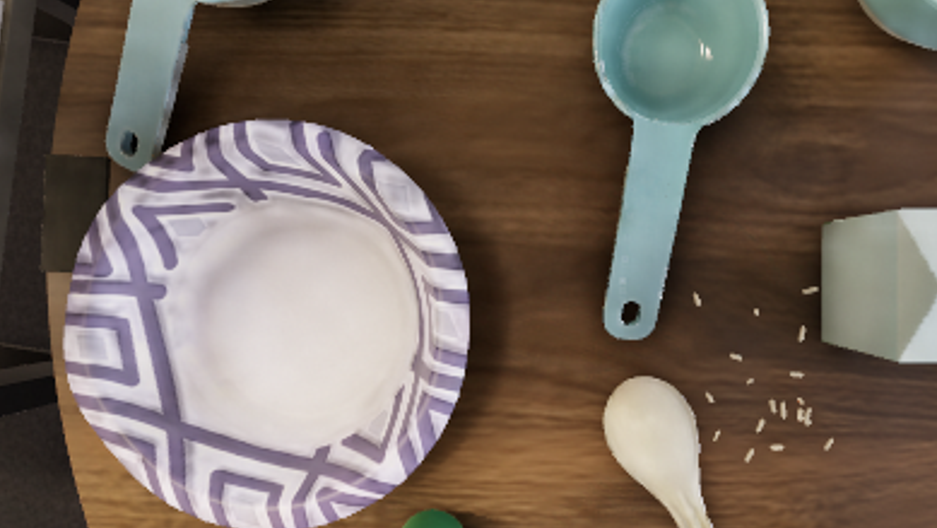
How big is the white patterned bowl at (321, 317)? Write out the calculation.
Real size ≈ 14.8 cm
Opposite edges: (126, 180), (414, 468)
Size in the image = sqrt((414 - 126)^2 + (468 - 180)^2) = 407 px
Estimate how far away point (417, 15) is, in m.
0.26
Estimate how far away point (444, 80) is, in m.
0.26
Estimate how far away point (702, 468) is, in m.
0.26
